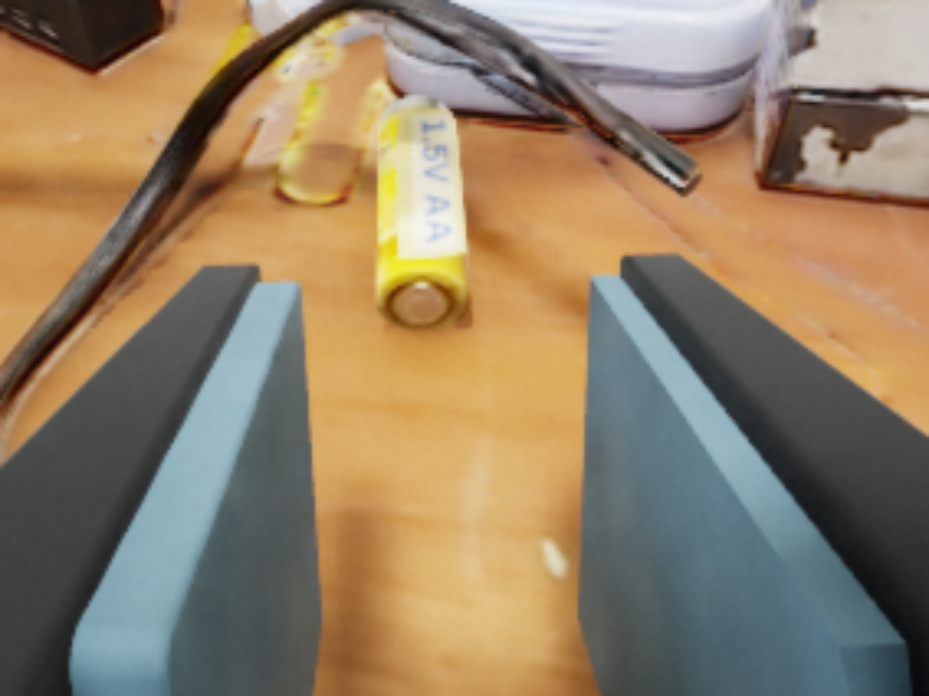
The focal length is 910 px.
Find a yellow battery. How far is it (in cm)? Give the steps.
Position in the image: (431, 287)
Endpoints: (378, 213), (462, 213)
Span in the image = 462 − 378 = 84 px
Physical span ≈ 1.3 cm
Depth = focal length × physical span ÷ span in the image = 910 × 1.3 ÷ 84 = 14.1 cm
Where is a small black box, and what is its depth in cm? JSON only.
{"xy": [96, 8], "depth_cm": 18.6}
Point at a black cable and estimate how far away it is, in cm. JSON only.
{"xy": [241, 77], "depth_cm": 14.7}
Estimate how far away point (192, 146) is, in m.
0.149
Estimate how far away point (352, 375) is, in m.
0.136
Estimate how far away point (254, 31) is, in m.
0.205
